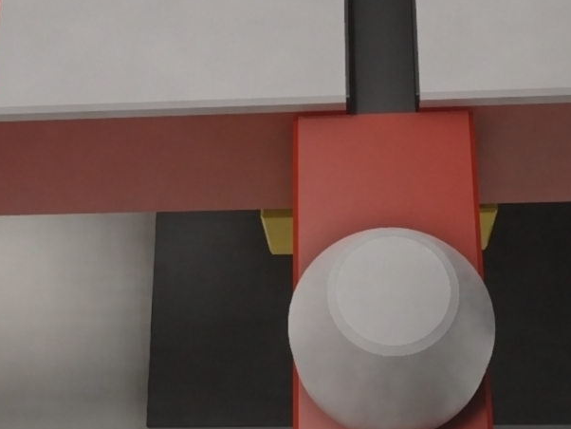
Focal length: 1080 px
camera range to the surface at (259, 245) (inches): 5.7
camera depth of the surface at (58, 250) (inches): 6.6
camera range to the surface at (531, 406) (inches): 5.3
the surface at (537, 168) distance from viewpoint (inches): 2.6
the surface at (566, 184) distance from viewpoint (inches): 2.7
the surface at (271, 322) observed depth (inches): 5.6
the surface at (23, 243) observed depth (inches): 6.6
